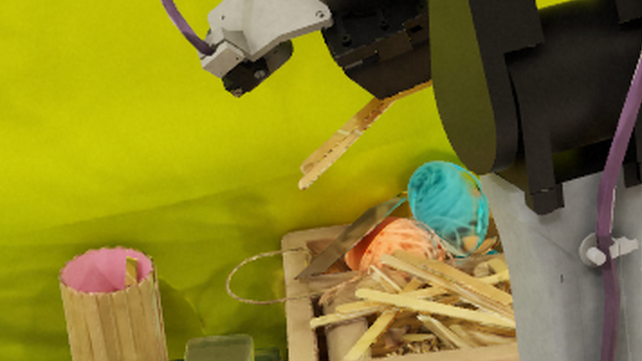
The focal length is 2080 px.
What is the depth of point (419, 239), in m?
1.34
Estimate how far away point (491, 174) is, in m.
0.90
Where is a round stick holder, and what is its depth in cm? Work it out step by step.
Pixel: (136, 343)
Edge pixels: (70, 348), (163, 332)
Span in pixels = √((163 - 70)² + (348 - 332)²) = 94 px
True span ≈ 6.2 cm
Depth = focal length × true span / span in pixels = 2080 × 6.2 / 94 = 137.2 cm
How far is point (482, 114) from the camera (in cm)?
86.4
